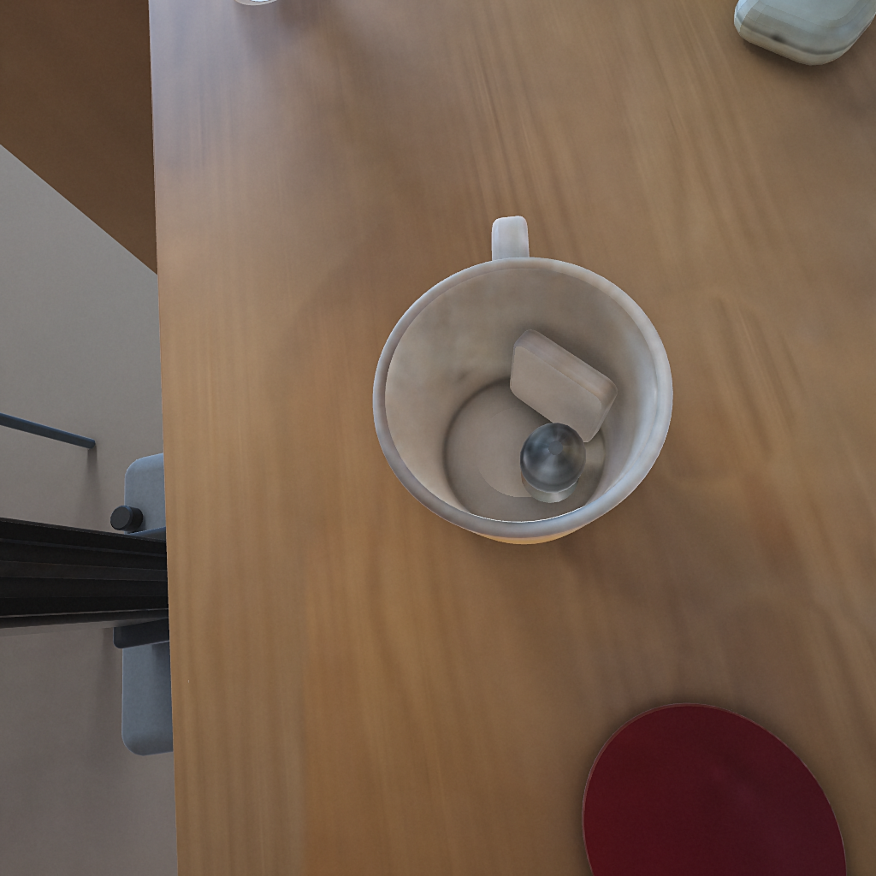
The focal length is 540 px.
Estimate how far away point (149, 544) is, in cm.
68.1
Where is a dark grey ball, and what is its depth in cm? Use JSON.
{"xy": [554, 462], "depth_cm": 19.2}
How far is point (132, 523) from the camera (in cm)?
86.4
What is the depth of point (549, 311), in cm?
18.9
